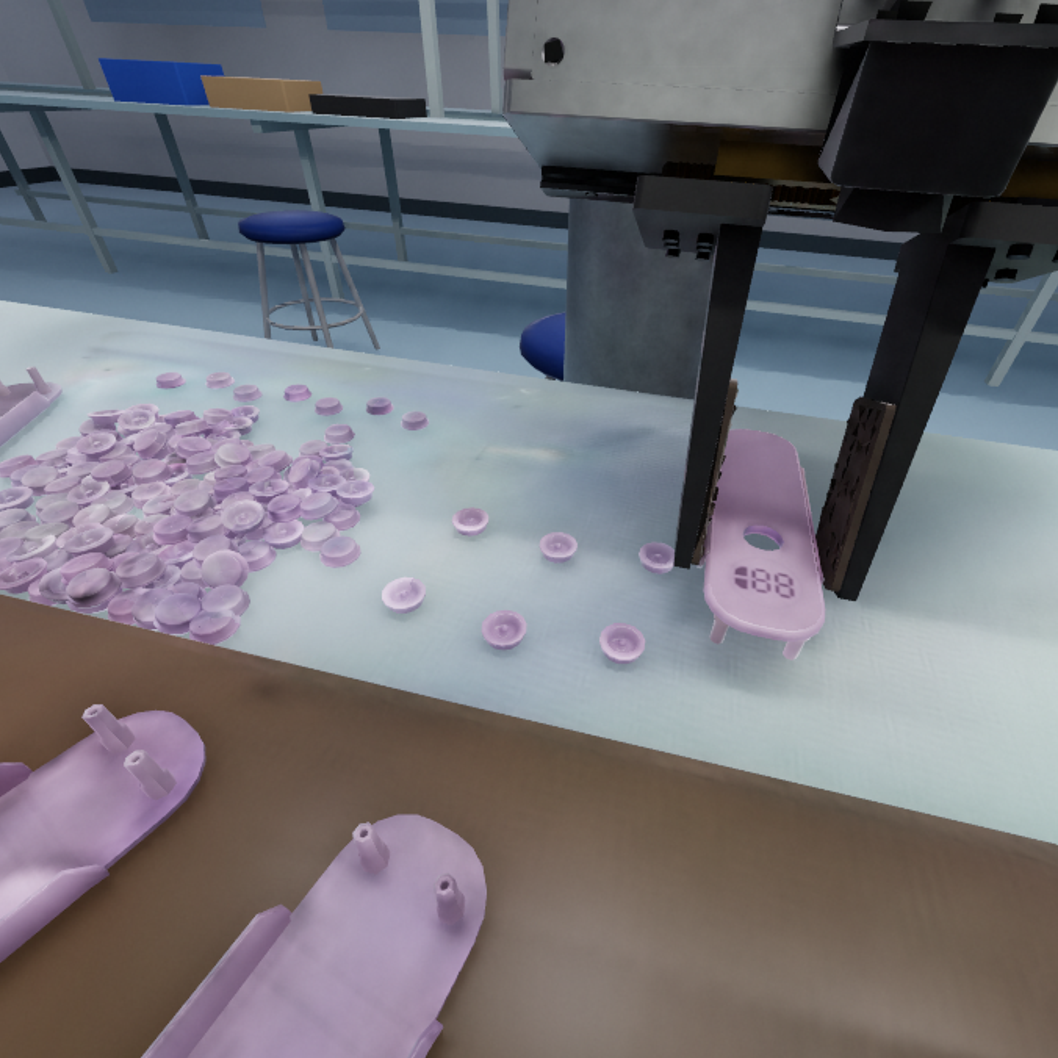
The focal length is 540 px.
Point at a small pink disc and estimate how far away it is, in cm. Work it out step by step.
Pixel: (620, 642)
Endpoints: (599, 643), (644, 643)
Size in pixels = 644 - 599 = 45 px
Physical size ≈ 1.1 cm
Distance from the camera = focal length × physical size / size in pixels = 540 × 1.1 / 45 = 13.2 cm
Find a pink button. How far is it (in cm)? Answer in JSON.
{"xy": [149, 550], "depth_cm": 15.6}
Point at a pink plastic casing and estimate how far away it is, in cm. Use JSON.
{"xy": [252, 1033], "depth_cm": 7.4}
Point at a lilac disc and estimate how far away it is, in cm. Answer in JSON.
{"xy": [230, 575], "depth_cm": 14.5}
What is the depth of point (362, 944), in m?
0.082
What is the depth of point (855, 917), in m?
0.089
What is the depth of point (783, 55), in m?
0.096
